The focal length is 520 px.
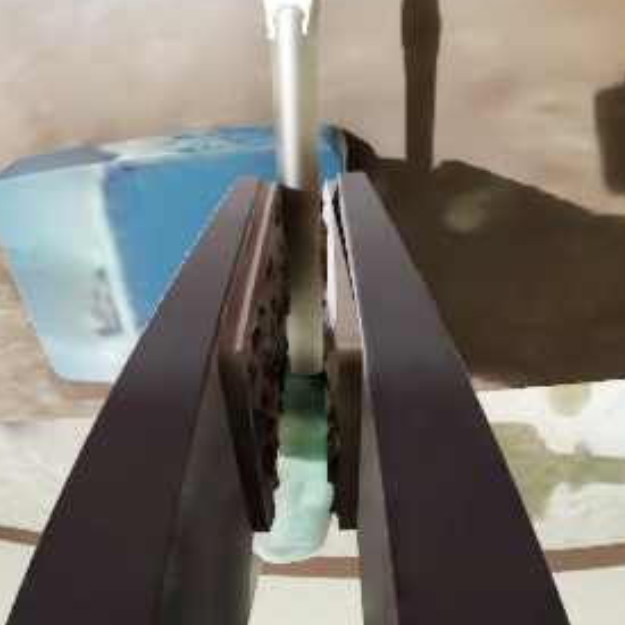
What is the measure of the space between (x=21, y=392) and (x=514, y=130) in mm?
209

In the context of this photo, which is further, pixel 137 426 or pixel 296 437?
pixel 296 437

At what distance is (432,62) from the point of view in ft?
0.323

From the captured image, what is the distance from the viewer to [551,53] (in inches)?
3.59

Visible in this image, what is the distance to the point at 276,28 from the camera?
6.3cm

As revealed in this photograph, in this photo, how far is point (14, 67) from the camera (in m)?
0.109

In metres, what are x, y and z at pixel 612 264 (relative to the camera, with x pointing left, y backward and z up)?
(-0.077, -0.119, 0.014)

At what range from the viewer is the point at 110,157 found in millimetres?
110

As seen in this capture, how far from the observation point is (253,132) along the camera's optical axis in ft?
0.358

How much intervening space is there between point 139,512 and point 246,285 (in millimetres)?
27

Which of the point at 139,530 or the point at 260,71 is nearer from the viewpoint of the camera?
the point at 139,530

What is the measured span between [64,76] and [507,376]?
149mm

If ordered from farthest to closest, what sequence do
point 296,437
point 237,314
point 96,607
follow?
point 296,437
point 237,314
point 96,607

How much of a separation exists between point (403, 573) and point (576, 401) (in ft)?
4.621

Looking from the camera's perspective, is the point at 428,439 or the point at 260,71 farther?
the point at 260,71

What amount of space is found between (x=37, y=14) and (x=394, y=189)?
98 mm

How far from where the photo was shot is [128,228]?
0.120 meters

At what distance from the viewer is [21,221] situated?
0.401 feet

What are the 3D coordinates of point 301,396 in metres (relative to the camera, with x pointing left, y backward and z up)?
(0.002, -0.093, -0.015)

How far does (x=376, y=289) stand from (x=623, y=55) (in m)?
0.090

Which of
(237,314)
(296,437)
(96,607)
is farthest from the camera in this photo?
(296,437)

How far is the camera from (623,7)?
0.265ft

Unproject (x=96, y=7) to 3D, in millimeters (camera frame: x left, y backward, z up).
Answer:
(49, -99, 71)
